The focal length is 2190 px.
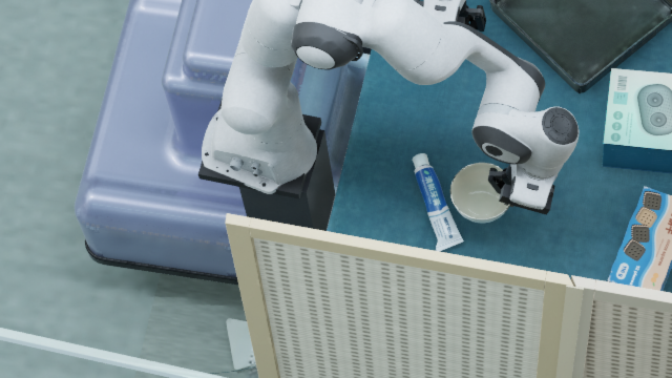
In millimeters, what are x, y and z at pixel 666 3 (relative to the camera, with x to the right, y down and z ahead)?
(657, -369, 4346)

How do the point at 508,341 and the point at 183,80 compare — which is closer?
the point at 508,341

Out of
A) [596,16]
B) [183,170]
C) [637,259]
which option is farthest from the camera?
[183,170]

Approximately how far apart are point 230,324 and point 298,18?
55.25 inches

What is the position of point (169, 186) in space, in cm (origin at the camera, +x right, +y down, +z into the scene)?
(-35.4, -0.6, 465.0)

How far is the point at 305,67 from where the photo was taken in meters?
4.524

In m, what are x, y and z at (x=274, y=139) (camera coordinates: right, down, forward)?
(-0.115, -0.093, 4.088)

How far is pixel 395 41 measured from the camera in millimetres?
3614

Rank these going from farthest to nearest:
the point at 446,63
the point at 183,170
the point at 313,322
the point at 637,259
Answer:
the point at 183,170 → the point at 637,259 → the point at 446,63 → the point at 313,322

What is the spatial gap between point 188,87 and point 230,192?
0.318m

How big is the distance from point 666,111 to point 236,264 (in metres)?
1.218

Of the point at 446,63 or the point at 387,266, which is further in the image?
the point at 446,63

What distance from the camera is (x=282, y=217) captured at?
171.86 inches

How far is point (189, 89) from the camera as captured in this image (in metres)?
4.410

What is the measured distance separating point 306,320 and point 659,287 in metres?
0.907

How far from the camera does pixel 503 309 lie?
3.173 m

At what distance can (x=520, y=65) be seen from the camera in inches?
151.07

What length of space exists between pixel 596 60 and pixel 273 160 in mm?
680

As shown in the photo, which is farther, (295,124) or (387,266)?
(295,124)

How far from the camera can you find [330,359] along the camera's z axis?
138.47 inches

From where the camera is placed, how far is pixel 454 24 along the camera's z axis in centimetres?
373.9

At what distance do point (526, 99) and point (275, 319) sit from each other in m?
0.694

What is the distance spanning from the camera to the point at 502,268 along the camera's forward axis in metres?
3.043
